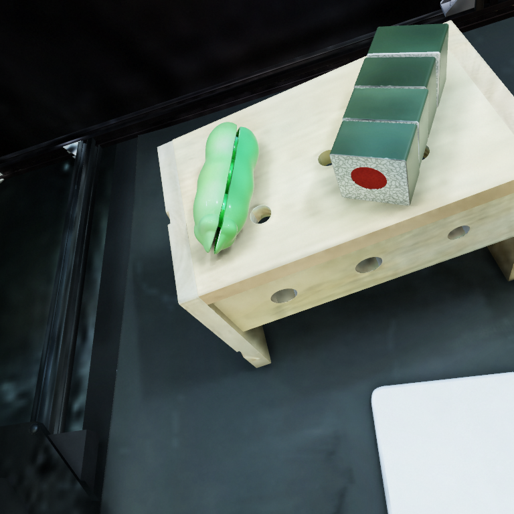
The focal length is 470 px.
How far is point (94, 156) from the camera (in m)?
0.545
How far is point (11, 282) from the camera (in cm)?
49.8
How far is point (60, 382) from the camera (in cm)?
39.9
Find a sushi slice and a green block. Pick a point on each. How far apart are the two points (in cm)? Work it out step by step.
Sushi slice: pixel (386, 68), depth: about 24.1 cm
Green block: pixel (379, 172), depth: about 22.4 cm
Offset across the image: about 5.6 cm
Depth offset = 24.1 - 22.4 = 1.7 cm
Distance = sqrt(offset across the image^2 + depth offset^2) = sqrt(5.6^2 + 1.7^2) = 5.9 cm
